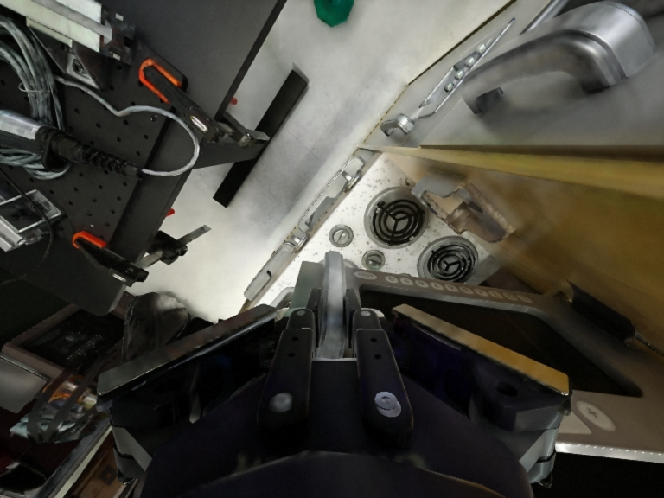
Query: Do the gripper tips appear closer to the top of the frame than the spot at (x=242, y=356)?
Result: yes
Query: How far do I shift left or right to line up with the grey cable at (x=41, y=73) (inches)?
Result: 12.5 inches to the left
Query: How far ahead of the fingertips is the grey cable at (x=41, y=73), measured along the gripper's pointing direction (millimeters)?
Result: 134 millimeters
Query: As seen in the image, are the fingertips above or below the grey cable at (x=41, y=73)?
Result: below
